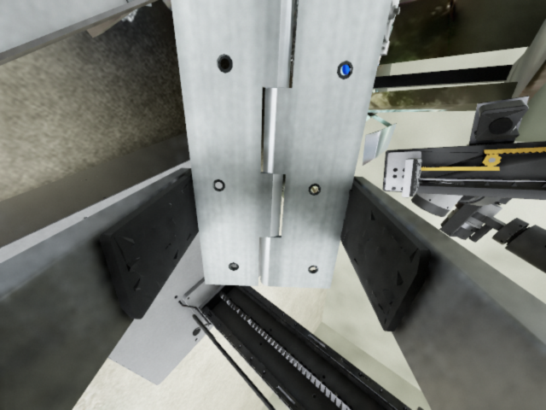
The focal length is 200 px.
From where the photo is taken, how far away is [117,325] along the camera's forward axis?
0.139ft

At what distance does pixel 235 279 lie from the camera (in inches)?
3.46

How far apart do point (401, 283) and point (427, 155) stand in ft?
0.664

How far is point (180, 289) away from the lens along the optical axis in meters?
0.563

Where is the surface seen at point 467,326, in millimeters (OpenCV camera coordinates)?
(29, 18, 30)

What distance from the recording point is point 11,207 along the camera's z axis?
40.8 cm

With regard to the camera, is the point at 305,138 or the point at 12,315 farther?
the point at 305,138

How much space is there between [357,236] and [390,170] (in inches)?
6.71

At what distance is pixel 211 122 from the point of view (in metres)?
0.062

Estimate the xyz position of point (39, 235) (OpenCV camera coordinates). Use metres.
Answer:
(-0.378, 0.049, 0.323)

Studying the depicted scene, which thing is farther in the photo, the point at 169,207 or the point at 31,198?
the point at 31,198

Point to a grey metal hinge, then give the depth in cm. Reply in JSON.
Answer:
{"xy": [299, 139], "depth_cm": 6.4}

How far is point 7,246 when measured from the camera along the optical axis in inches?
11.85

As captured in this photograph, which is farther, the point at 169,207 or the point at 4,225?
the point at 4,225

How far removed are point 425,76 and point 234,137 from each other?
0.968 m

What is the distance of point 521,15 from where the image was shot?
1.217 ft

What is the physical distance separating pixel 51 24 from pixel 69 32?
20 mm

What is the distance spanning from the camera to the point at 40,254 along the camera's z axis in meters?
0.030
